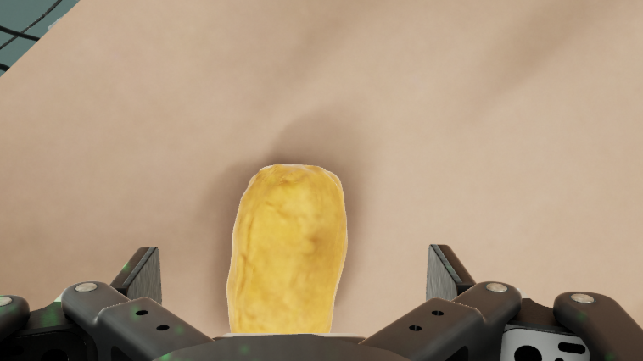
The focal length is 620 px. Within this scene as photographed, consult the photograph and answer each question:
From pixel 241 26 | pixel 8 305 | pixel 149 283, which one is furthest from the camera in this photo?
pixel 241 26

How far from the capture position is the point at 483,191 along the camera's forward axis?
0.908 feet

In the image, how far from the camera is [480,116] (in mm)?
274

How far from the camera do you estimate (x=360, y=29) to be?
0.27 metres

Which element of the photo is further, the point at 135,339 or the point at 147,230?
the point at 147,230

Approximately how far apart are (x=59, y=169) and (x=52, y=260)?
4.2 cm

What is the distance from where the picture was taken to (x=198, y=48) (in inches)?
10.61

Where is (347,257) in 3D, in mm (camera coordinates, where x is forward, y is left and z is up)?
(278, -12, -35)

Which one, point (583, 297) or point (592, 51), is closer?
point (583, 297)

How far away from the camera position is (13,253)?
27.5 centimetres

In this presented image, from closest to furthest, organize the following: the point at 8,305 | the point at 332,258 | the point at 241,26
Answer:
1. the point at 8,305
2. the point at 332,258
3. the point at 241,26

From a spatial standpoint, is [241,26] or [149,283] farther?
[241,26]

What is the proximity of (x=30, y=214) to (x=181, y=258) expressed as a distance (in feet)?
0.23

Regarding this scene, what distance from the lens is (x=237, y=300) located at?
243 millimetres

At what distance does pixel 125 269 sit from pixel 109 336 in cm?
4.8

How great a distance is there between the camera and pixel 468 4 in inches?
10.64

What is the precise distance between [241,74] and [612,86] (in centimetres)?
16.2

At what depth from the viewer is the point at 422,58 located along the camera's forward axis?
27.2 cm

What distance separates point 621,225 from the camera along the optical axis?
0.28 metres

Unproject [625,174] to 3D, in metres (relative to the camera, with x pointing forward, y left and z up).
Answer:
(0.277, -0.134, 0.003)

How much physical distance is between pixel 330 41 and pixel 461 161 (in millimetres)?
78

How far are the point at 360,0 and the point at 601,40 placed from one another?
10.6 centimetres

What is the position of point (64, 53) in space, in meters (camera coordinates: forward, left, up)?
(0.269, 0.112, 0.056)
